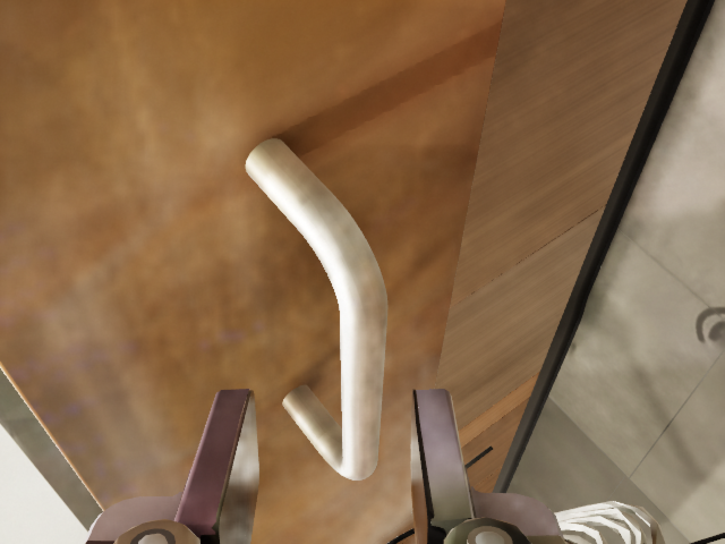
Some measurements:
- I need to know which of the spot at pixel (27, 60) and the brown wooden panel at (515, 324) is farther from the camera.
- The brown wooden panel at (515, 324).
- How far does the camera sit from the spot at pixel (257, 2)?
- Approx. 12.6 centimeters.
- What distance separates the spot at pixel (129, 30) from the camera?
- Approx. 11.5 centimeters.
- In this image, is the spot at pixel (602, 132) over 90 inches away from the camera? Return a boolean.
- False
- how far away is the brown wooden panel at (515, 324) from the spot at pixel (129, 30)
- Approx. 124.4 centimeters.
